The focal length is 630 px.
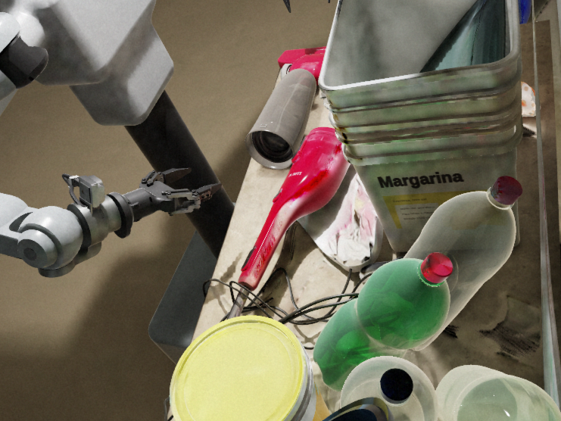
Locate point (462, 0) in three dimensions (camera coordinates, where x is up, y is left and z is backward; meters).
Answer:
(0.321, -0.278, -0.972)

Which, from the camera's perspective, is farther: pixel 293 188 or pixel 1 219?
pixel 293 188

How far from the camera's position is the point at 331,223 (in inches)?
44.59

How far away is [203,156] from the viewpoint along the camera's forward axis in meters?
1.627

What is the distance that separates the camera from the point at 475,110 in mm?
777

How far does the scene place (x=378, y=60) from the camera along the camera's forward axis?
1.073 m

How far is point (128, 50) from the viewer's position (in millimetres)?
1305

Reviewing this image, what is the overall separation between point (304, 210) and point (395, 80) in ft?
1.294

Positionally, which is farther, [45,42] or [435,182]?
[45,42]

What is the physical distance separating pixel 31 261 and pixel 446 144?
2.050 feet

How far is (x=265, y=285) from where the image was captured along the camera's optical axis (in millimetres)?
1105

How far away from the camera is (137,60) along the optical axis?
1345 mm

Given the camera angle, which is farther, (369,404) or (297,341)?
(297,341)

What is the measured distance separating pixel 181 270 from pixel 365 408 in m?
1.569

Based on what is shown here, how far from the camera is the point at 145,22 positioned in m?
1.347

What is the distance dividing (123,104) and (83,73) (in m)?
0.136

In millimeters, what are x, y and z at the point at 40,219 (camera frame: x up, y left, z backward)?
(-14, 360, -928)
